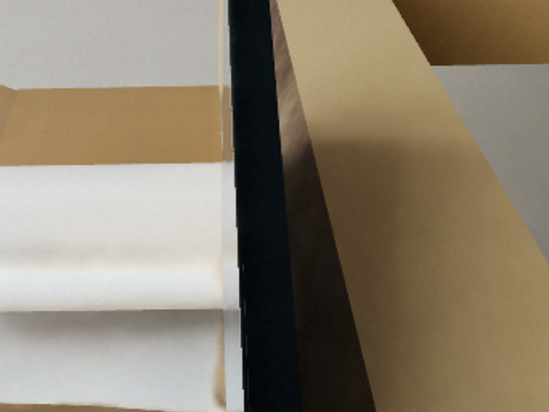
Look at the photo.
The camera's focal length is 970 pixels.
From where this photo was taken, how far away is the white paper tube @ column 151, row 210?
1. 8.4 cm
2. 12.6 cm
3. 19.0 cm
4. 28.6 cm
4
In three-dimensional space, how far apart are the spot at pixel column 275, row 364 and the white paper tube @ column 151, row 210?
1. 20.7 cm
2. 38.9 cm
1
How far away does the spot at pixel column 127, row 21 sit from the point where this was shot?
1. 123.0 cm
2. 269.5 cm
3. 590.6 cm
4. 1294.3 cm
1
Pick the nearer of the spot at pixel column 275, row 364 and the spot at pixel column 121, row 281.
1. the spot at pixel column 275, row 364
2. the spot at pixel column 121, row 281
1
What distance is the spot at pixel column 272, row 111 from the camera at?
1. 21.0 cm
2. 10.3 cm
2
Work out how far the spot at pixel column 201, row 10 is from the camera's viewpoint.
1. 123.0 cm
2. 29.4 cm
3. 251.5 cm
4. 60.2 cm
1
